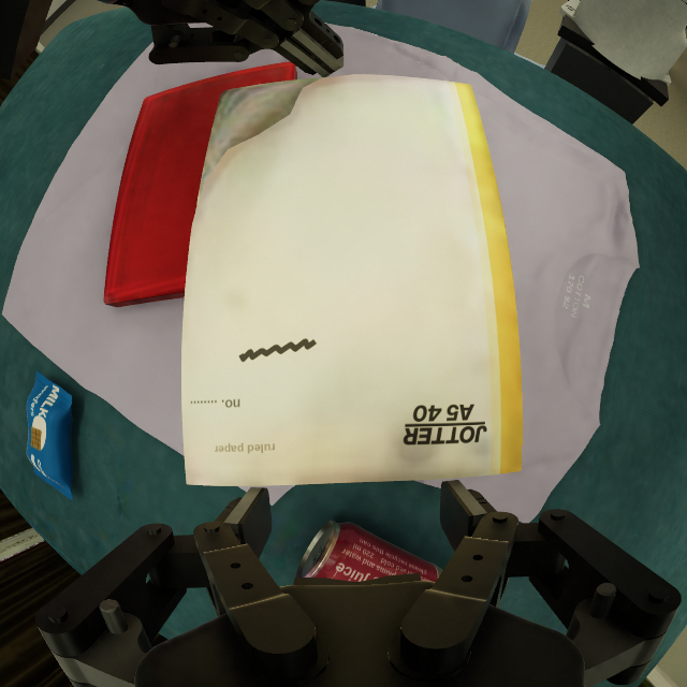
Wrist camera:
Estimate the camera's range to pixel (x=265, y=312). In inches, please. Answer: about 5.6 inches
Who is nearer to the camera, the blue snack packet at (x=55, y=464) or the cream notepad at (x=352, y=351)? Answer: the cream notepad
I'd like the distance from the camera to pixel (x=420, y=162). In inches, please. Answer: about 5.9 inches
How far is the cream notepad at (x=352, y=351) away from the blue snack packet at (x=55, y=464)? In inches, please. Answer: about 11.3 inches
